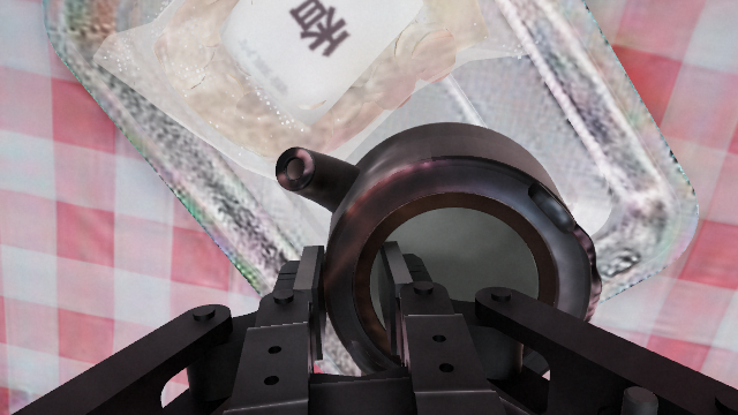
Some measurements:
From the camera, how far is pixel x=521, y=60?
19.4 cm
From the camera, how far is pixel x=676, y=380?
7.8 cm
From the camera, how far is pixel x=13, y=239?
24.0 cm
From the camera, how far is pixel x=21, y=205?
23.4 cm
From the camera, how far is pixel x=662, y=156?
18.5 cm
